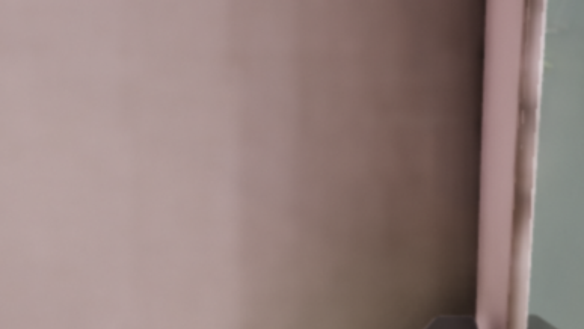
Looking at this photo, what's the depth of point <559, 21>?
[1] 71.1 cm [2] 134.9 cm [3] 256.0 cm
[1] 71.1 cm
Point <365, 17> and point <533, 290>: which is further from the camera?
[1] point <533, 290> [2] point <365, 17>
[1] point <533, 290>
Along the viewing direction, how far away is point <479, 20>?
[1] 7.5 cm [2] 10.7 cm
[2] 10.7 cm
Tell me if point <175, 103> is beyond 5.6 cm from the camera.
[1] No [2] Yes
[2] Yes
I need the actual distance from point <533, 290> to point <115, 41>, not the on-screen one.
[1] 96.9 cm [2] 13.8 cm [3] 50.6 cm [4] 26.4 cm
[3] 50.6 cm
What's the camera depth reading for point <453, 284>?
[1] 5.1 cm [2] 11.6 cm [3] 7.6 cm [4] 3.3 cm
[2] 11.6 cm
